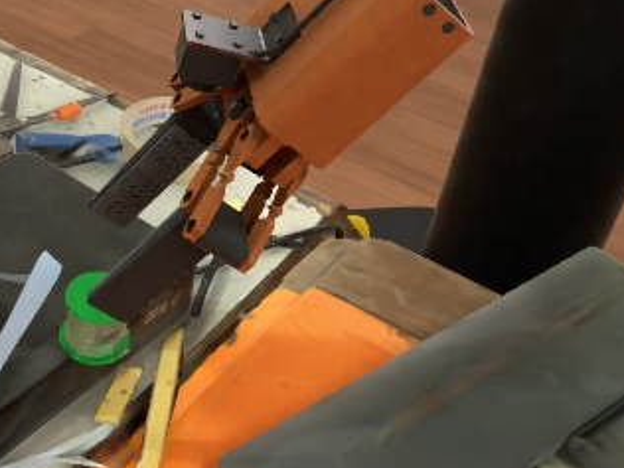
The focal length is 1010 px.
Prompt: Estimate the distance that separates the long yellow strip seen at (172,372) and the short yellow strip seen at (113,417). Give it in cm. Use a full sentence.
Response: Between the long yellow strip seen at (172,372) and the short yellow strip seen at (113,417), the distance is 4.5cm.

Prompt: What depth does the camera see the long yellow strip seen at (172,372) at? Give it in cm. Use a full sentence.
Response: The z-distance from the camera to the long yellow strip seen at (172,372) is 53.9cm.

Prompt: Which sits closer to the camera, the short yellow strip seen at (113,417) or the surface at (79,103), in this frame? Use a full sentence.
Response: Looking at the short yellow strip seen at (113,417) and the surface at (79,103), the camera sits closer to the short yellow strip seen at (113,417).

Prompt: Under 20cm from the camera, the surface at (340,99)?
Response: No.

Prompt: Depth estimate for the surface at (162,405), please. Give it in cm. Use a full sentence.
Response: The range from the camera to the surface at (162,405) is 51.9cm.

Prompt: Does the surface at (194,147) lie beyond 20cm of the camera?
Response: Yes.

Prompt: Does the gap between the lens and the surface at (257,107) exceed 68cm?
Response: No.

